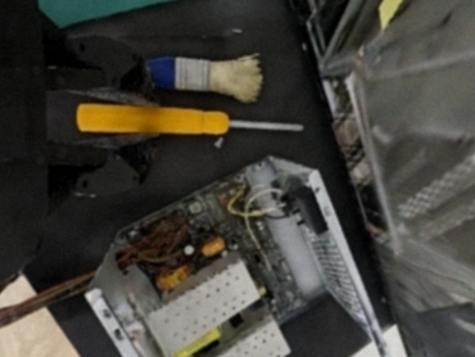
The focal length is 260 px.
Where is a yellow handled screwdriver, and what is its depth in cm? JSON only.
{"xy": [194, 118], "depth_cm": 19.3}
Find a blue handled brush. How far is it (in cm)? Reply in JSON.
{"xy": [184, 73], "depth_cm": 20.6}
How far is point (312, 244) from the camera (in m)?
0.241
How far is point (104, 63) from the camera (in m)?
0.119
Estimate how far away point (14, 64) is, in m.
0.063
